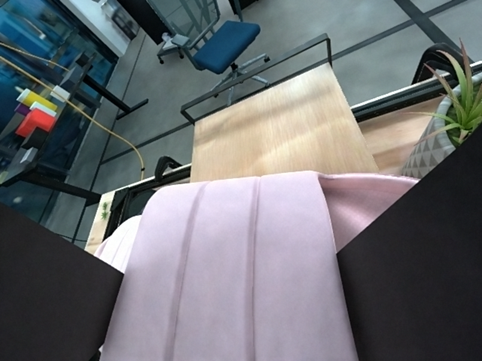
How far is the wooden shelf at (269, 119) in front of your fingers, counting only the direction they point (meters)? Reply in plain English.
Looking down the gripper's axis, the fingertips are behind the wooden shelf at (269, 119) by 0.148 meters.

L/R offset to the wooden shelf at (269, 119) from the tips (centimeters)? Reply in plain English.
Lining my fingers up with the wooden shelf at (269, 119) takes a sideways move of 4.4 centimeters to the right.

